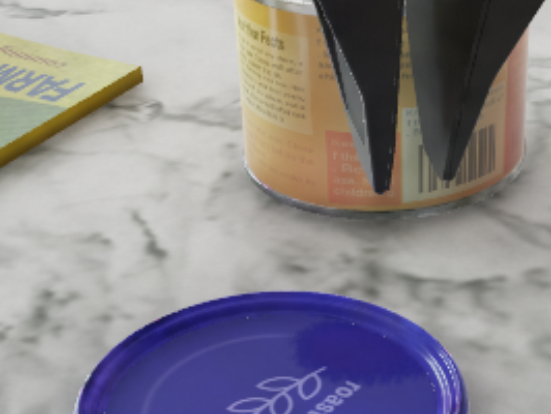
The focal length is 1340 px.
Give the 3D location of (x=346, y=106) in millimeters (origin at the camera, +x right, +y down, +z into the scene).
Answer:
(15, -22, 293)

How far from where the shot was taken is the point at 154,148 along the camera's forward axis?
1.398 ft

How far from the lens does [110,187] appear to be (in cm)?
40.4

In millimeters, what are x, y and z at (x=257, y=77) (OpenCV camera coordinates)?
(-5, -36, 376)

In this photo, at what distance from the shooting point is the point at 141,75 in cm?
47.0

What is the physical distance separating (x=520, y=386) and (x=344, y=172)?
0.295 feet

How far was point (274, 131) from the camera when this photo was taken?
378 millimetres

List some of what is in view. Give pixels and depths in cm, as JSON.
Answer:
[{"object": "blue lid", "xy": [187, 383], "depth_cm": 30.6}]

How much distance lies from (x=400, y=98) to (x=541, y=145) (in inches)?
2.79

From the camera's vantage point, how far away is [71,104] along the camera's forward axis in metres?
0.443

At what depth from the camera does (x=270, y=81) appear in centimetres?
37.1

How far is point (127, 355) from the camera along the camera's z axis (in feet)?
1.033

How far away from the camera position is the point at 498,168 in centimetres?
38.3
